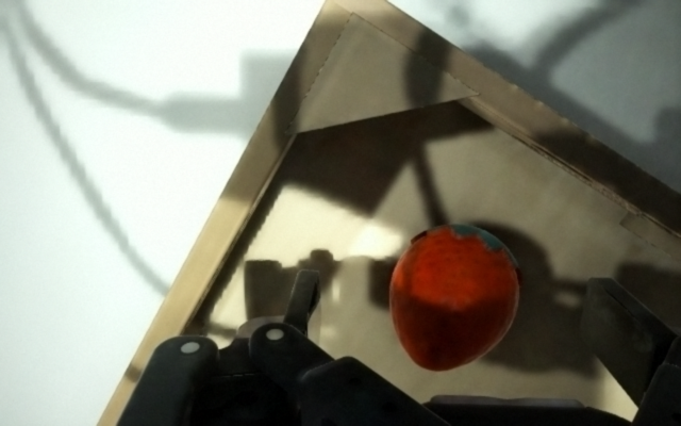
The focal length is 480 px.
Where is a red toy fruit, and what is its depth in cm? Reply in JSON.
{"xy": [433, 325], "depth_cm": 14.9}
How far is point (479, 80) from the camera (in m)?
0.119
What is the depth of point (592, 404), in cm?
20.3
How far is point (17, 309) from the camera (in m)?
0.201
